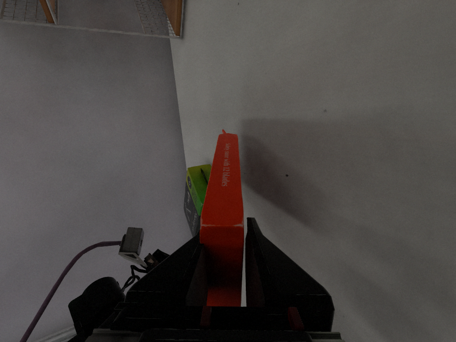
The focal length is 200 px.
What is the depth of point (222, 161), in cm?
18.1
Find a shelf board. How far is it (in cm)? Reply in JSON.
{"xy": [174, 11], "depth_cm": 45.2}
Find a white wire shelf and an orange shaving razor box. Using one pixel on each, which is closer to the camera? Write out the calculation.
White wire shelf: at (3, 7), depth ≈ 36.8 cm
Orange shaving razor box: at (216, 223), depth ≈ 10.8 cm
Depths: 10.8 < 36.8
Answer: orange shaving razor box
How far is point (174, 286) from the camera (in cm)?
7.9
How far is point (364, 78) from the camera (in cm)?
14.4
